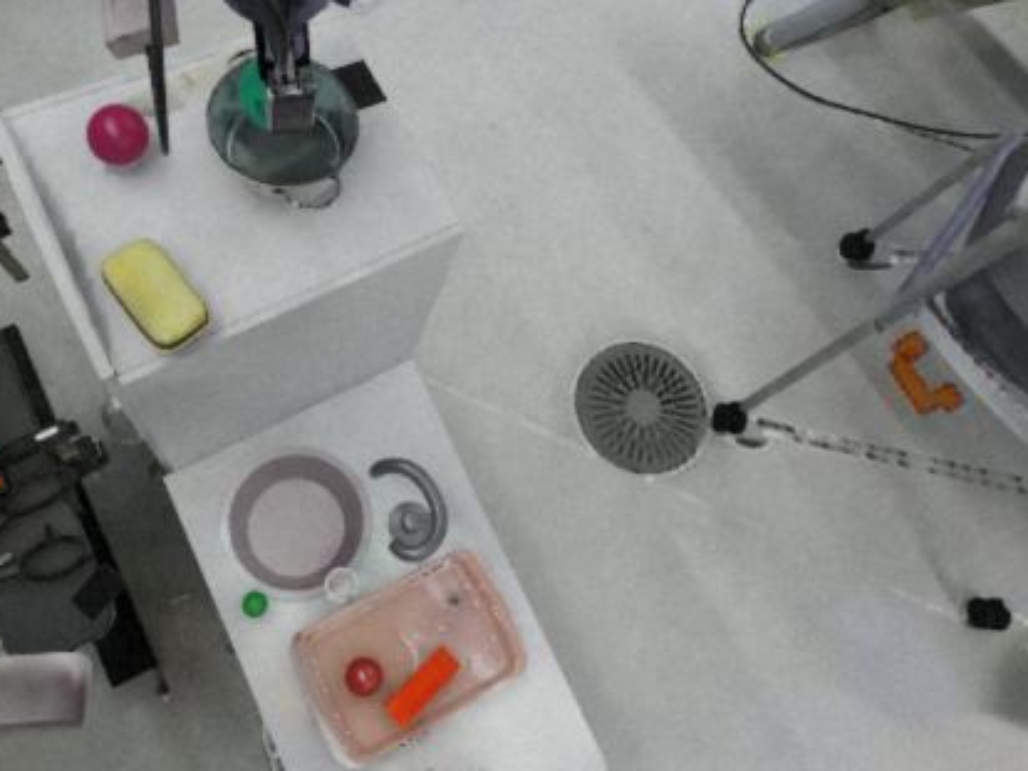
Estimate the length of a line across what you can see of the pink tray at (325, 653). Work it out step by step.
Actual size ≈ 23.4 cm
Edge pixels: (310, 710), (506, 604)
Apparent size = √((506 - 310)² + (710 - 604)²) = 223 px
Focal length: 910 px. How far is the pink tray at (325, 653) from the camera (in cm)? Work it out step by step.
Distance from the camera = focal length × actual size / apparent size = 910 × 23.4 / 223 = 95.5 cm
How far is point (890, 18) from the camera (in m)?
2.01
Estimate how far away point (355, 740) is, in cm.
93.8
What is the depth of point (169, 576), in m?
1.45
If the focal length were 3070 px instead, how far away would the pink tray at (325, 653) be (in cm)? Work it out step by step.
Distance from the camera = focal length × actual size / apparent size = 3070 × 23.4 / 223 = 322.1 cm
